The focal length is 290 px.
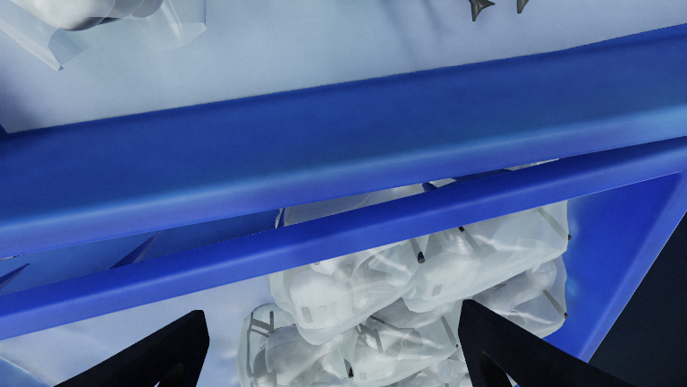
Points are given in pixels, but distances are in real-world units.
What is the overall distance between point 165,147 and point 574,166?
0.20 m

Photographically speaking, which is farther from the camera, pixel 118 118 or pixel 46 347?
pixel 46 347

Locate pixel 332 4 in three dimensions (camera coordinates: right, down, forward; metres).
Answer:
(-0.006, -0.101, 0.157)

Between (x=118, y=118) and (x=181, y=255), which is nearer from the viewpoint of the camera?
(x=181, y=255)

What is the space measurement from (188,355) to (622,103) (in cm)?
20.4

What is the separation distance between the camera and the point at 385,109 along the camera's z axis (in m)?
0.15

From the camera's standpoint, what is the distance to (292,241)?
0.14 metres

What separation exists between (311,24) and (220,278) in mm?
141

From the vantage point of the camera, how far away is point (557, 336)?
291 millimetres

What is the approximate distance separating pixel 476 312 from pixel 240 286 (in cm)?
23.1

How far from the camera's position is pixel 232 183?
11.8 cm

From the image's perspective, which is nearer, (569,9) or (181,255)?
(181,255)

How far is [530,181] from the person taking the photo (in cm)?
14.5

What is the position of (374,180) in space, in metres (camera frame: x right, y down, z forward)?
(0.013, -0.006, 0.126)

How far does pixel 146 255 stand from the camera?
0.598ft

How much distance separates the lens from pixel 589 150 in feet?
0.45

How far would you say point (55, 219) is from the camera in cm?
11.3

